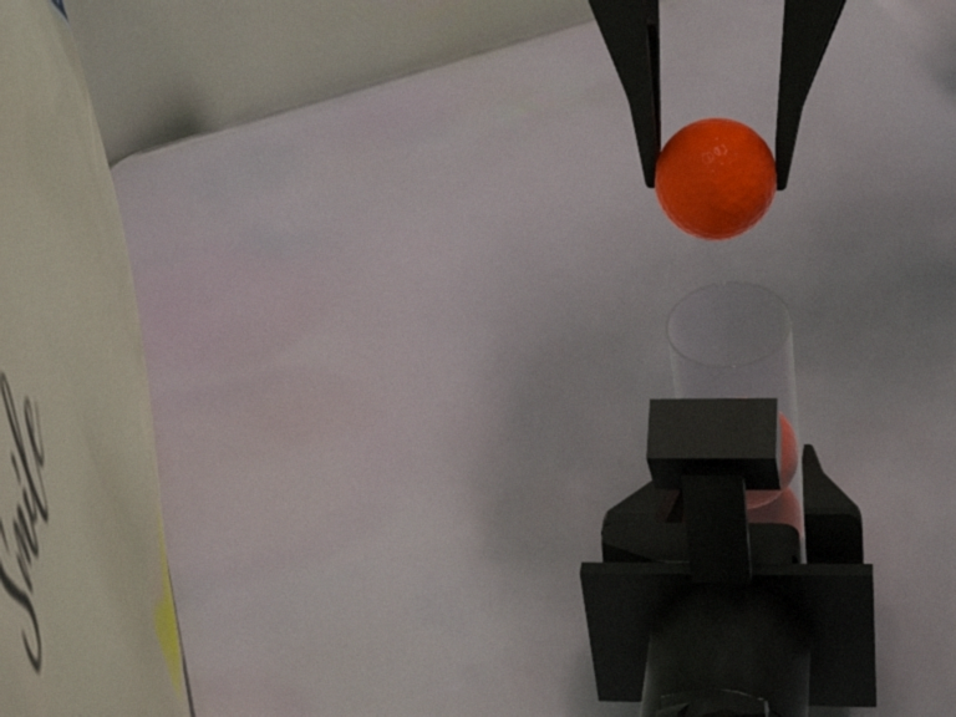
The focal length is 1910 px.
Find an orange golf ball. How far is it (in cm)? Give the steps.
Position in the image: (728, 179)
Endpoints: (654, 179), (776, 179)
Apparent span = 776 - 654 = 122 px
Actual span ~ 4.2 cm
Depth = focal length * actual span / apparent span = 1910 * 4.2 / 122 = 65.8 cm
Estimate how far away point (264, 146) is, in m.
1.063
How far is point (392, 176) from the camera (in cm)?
102.3
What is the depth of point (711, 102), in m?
1.023
